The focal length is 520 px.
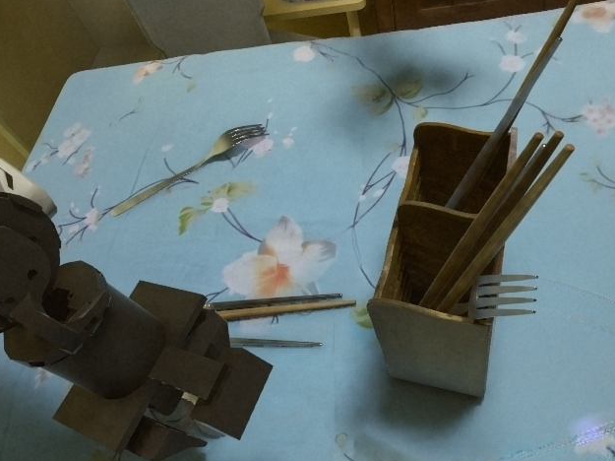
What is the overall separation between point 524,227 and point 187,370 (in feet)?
1.046

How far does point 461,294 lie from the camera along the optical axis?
311mm

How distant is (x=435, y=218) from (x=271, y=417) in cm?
21.0

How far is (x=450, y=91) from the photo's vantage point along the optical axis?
567 mm

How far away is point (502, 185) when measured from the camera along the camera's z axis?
0.233 m

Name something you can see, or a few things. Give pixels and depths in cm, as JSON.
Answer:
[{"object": "bamboo chopstick", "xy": [553, 170], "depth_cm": 20.9}, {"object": "metal chopstick", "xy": [467, 177], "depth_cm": 36.2}, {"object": "silver fork", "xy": [229, 139], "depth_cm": 58.2}]

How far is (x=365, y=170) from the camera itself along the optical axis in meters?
0.531

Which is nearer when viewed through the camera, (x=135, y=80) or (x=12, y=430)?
(x=12, y=430)

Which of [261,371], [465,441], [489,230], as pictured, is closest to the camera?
[489,230]

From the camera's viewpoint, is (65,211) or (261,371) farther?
(65,211)

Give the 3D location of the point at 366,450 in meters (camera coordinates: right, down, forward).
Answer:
(0.044, 0.163, 0.389)

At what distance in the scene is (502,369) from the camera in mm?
396

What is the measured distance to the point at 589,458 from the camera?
13.78 inches

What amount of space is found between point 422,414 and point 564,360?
11.6 cm

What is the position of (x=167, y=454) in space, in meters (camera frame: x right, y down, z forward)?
(-0.088, 0.141, 0.338)

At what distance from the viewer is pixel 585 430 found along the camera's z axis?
360 millimetres

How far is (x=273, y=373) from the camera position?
17.27 inches

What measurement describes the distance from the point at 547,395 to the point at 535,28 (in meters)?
0.427
